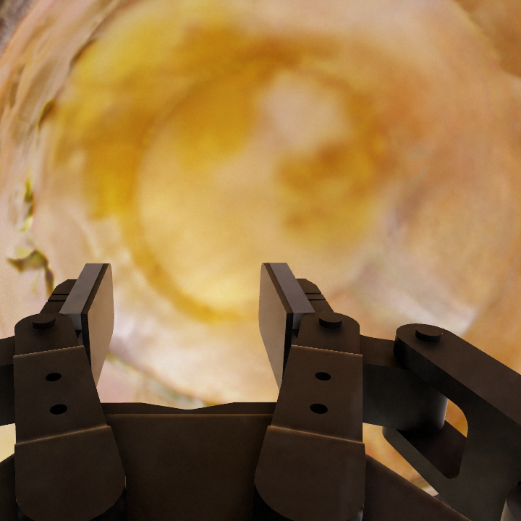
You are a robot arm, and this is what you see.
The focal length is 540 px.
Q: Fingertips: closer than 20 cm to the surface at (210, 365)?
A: no
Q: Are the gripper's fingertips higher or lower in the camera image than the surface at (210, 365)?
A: higher
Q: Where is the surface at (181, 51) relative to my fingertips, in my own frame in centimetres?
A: 0.2 to the left, 7.4 up and 27.7 forward
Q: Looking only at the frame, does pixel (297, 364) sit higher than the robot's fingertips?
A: no
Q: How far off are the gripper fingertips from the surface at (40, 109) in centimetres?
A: 25.6
